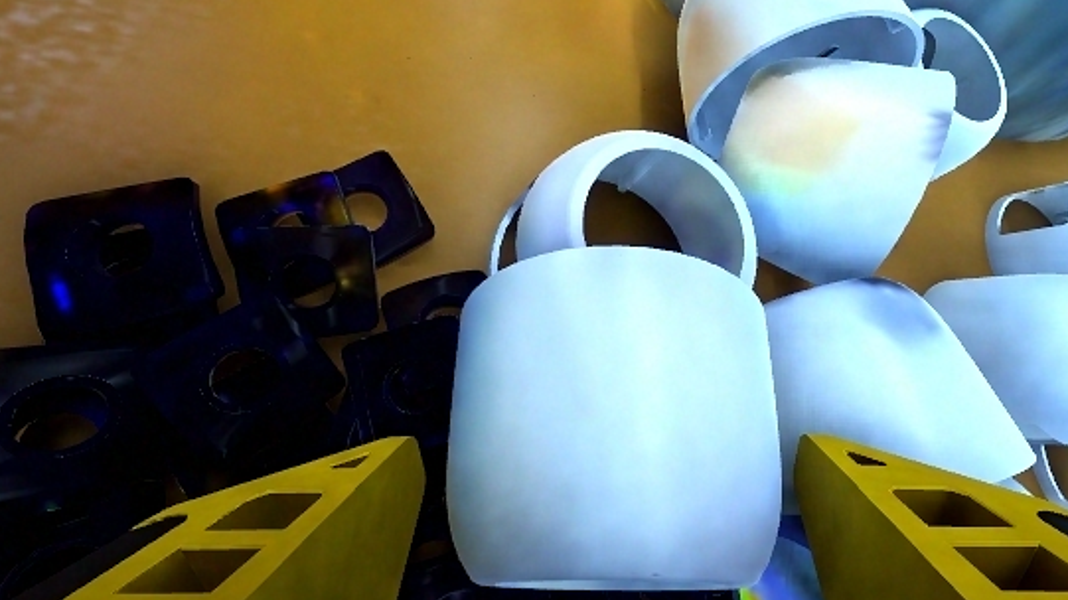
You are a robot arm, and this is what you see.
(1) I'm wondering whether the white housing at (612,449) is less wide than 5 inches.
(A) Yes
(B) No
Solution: (A)
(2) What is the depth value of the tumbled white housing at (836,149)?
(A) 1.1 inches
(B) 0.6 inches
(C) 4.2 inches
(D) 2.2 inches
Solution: (C)
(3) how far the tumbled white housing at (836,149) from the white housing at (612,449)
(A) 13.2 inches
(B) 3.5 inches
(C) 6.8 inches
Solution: (B)
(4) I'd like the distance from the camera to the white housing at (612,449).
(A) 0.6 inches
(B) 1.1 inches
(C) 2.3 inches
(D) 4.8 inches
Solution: (C)
